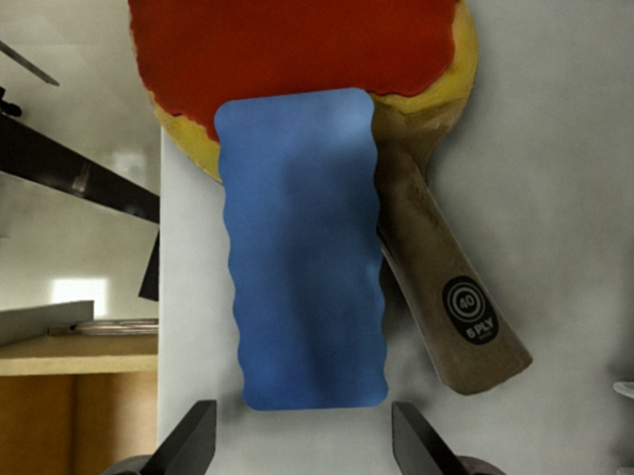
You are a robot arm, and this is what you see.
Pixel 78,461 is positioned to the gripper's left.
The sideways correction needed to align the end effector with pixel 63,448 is 247 millimeters left.
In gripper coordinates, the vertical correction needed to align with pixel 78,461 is 139 millimeters down.
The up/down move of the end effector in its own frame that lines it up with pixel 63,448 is 119 millimeters down.
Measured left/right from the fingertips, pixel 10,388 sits 248 millimeters left.
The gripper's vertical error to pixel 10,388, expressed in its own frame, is 36 millimeters down.
